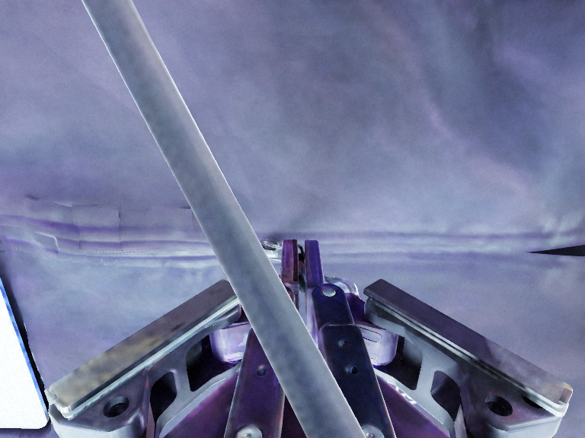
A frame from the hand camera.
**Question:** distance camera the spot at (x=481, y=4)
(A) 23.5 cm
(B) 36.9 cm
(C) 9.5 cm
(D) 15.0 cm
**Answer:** (D) 15.0 cm

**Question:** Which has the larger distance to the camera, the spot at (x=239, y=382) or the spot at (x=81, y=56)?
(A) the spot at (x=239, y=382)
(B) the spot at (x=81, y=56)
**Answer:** (B) the spot at (x=81, y=56)

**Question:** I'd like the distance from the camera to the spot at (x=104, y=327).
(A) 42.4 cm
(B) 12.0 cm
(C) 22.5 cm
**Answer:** (C) 22.5 cm

